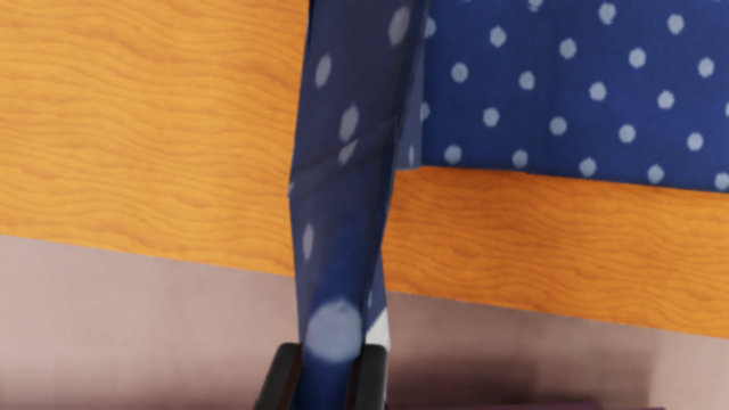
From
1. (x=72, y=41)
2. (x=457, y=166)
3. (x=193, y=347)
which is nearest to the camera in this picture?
(x=72, y=41)

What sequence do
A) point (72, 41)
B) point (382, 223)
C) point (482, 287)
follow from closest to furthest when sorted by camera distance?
point (382, 223)
point (72, 41)
point (482, 287)

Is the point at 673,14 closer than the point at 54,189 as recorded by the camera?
No

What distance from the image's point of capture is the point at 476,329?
483 mm

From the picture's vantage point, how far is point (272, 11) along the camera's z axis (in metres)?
0.367

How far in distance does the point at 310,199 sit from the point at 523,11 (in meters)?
0.221

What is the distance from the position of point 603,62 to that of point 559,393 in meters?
0.206

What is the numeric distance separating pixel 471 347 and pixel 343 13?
1.017 ft

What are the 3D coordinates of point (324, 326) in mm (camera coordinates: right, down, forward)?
(-8, 23, 161)

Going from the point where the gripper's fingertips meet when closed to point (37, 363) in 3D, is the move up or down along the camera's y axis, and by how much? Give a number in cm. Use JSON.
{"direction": "down", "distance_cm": 4.4}

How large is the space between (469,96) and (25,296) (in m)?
0.244

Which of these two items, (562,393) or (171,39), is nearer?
(171,39)

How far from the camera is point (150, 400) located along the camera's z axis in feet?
1.469

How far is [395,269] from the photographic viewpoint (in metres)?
0.393

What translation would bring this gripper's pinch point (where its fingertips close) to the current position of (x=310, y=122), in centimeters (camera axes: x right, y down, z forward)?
(-0.7, -5.8, 4.5)

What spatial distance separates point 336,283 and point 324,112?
0.055m

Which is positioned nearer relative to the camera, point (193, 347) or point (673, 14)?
point (673, 14)

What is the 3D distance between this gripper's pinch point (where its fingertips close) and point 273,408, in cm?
3.2

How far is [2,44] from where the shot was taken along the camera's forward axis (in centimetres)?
34.6

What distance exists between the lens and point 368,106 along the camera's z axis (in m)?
0.188

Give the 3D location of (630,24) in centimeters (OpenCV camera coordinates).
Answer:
(12.5, -8.5, 39.9)

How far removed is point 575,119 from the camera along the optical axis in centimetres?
39.8

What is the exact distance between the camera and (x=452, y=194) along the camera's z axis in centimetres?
39.5

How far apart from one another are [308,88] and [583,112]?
0.702 feet

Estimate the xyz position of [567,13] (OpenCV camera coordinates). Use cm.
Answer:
(9.4, -8.9, 39.1)

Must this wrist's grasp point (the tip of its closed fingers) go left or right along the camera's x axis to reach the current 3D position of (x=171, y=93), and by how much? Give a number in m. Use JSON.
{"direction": "left", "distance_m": 0.076}

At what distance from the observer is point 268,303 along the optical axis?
45.5 centimetres
